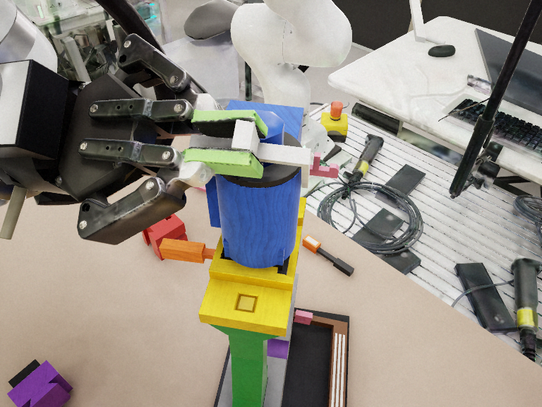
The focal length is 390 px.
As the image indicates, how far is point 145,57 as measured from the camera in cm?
23.7

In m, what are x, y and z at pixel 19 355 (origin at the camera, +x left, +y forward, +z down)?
(0.358, 0.559, 0.216)

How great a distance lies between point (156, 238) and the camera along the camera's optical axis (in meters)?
0.64

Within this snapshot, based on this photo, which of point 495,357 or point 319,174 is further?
point 495,357

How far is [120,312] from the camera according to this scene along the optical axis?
607 millimetres

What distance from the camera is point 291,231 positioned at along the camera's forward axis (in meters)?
0.30

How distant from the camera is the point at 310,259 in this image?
0.68 meters

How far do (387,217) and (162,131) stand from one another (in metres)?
0.77

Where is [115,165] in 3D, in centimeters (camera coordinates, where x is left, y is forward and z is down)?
(9.2, 23.1, -2.2)

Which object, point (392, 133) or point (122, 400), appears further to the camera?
point (392, 133)

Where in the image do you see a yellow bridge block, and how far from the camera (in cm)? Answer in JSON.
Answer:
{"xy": [226, 274], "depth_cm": 31.2}

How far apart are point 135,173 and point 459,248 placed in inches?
33.03

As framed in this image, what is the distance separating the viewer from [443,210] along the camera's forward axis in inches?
38.45

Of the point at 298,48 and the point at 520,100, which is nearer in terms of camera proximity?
the point at 298,48

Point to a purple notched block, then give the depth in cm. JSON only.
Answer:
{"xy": [39, 389], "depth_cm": 47.7}

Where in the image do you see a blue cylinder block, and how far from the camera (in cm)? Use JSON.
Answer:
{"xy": [269, 215], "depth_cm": 27.0}

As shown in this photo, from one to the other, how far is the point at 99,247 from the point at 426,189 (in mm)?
795

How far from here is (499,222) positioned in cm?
95.1

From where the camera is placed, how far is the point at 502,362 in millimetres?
561

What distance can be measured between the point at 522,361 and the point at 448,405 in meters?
0.14
